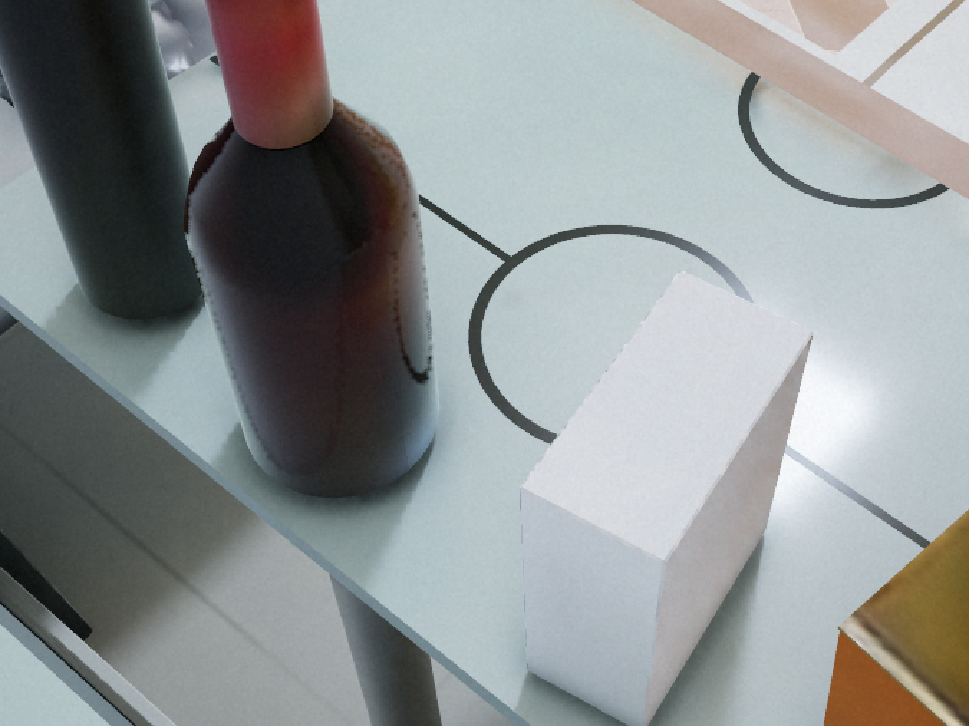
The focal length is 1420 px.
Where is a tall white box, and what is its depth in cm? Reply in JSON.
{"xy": [623, 557], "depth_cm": 39.5}
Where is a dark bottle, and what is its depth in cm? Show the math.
Location: (317, 426)
Opposite edges: (211, 325), (426, 277)
Size in pixels = √((426 - 211)² + (325 - 277)²) = 220 px
Actual size ≈ 7.1 cm
Distance from the camera = focal length · actual size / size in pixels = 1420 · 7.1 / 220 = 45.8 cm
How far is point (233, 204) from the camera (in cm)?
42.2
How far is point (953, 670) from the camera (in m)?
0.371
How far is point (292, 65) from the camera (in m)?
0.391
